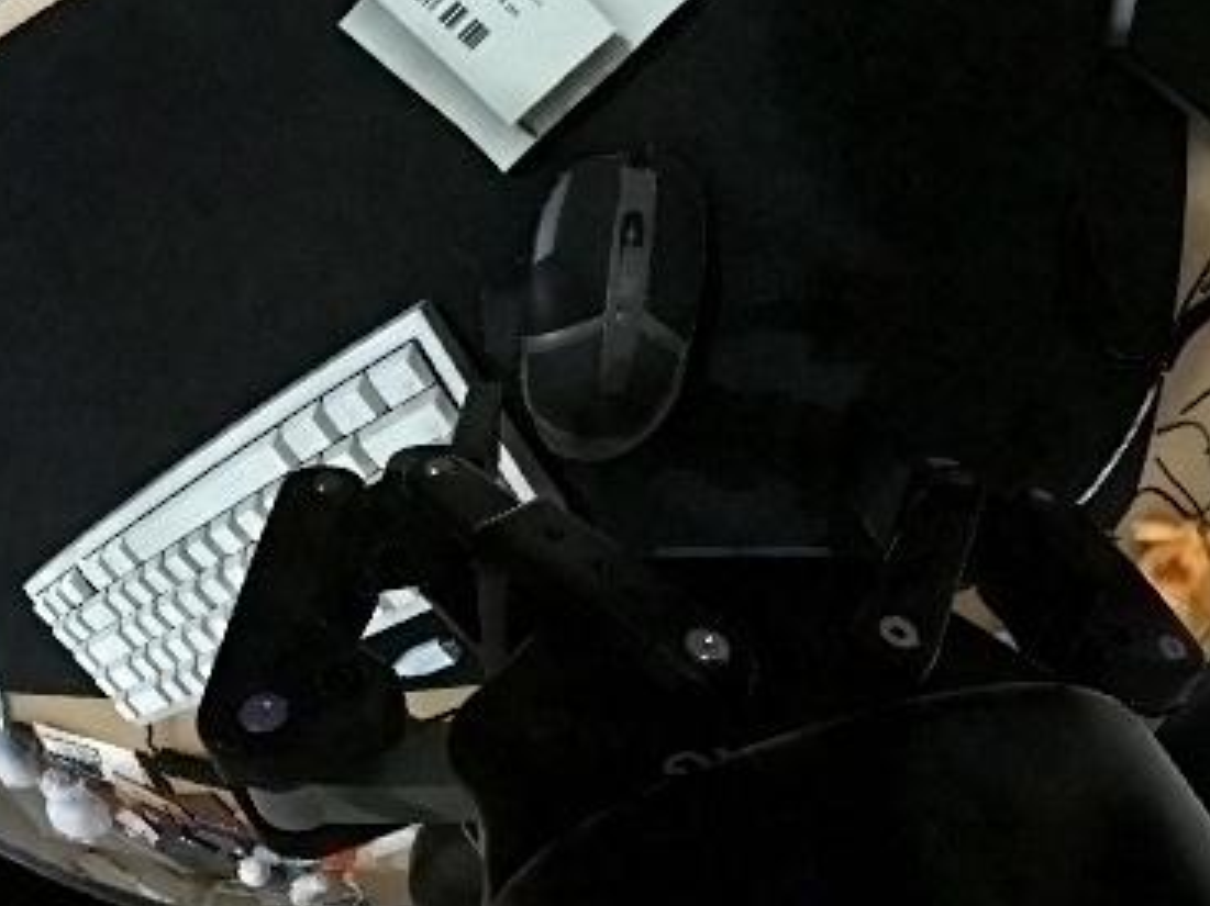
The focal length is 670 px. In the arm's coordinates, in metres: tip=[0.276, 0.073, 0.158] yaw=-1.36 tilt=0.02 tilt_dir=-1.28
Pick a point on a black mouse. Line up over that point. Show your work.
Black mouse: at (591, 261)
Going straight down, the gripper lands at: (638, 326)
Error right in the image: about -0.017 m
Error up in the image: about 0.020 m
Image right, in the arm's axes = (cos(yaw), sin(yaw)) = (cos(-1.36), sin(-1.36)) = (0.209, -0.978)
Image up, in the arm's axes = (-sin(yaw), cos(yaw)) = (0.978, 0.209)
Move = error right * image right + error up * image up = -0.017 * (0.209, -0.978) + 0.020 * (0.978, 0.209) = (0.016, 0.021) m
Goal = tip + move = (0.276, 0.073) + (0.016, 0.021) = (0.292, 0.094) m
Distance to move = sqrt(0.016^2 + 0.021^2) = 0.026 m
Lined up already (within 0.02 m)? 0.026 >= 0.02, so no
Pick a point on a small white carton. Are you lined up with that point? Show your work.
Small white carton: at (522, 57)
Going straight down, the gripper lands at: (638, 326)
Error right in the image: about -0.043 m
Error up in the image: about 0.089 m
Image right, in the arm's axes = (cos(yaw), sin(yaw)) = (cos(-1.36), sin(-1.36)) = (0.209, -0.978)
Image up, in the arm's axes = (-sin(yaw), cos(yaw)) = (0.978, 0.209)
Move = error right * image right + error up * image up = -0.043 * (0.209, -0.978) + 0.089 * (0.978, 0.209) = (0.078, 0.061) m
Goal = tip + move = (0.276, 0.073) + (0.078, 0.061) = (0.354, 0.134) m
Distance to move = sqrt(0.078^2 + 0.061^2) = 0.099 m
Lined up (within 0.02 m)? 0.099 >= 0.02, so no
